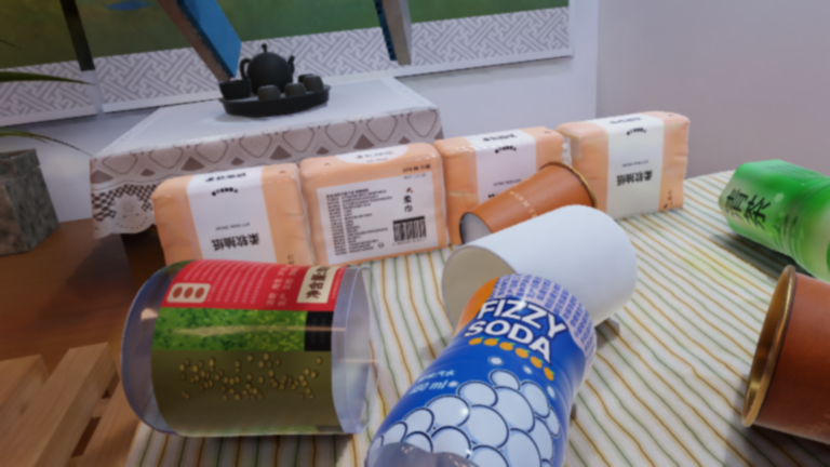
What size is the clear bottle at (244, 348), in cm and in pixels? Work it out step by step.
Real size: about 13.0 cm
Opposite edges: (121, 348), (380, 348)
Size in pixels = 380 - 121 = 259 px
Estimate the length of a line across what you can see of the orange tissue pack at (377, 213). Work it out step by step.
Real size: about 9.1 cm
Opposite edges: (368, 150), (384, 258)
Size in pixels = sqrt((384 - 368)^2 + (258 - 150)^2) = 109 px
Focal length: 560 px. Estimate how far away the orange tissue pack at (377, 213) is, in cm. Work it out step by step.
Distance = focal length * real size / size in pixels = 560 * 9.1 / 109 = 46.8 cm
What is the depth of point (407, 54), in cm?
24.4
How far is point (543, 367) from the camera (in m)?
0.218
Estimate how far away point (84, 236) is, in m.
1.600
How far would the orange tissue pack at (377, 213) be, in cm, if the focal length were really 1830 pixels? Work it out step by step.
Distance = focal length * real size / size in pixels = 1830 * 9.1 / 109 = 152.8 cm
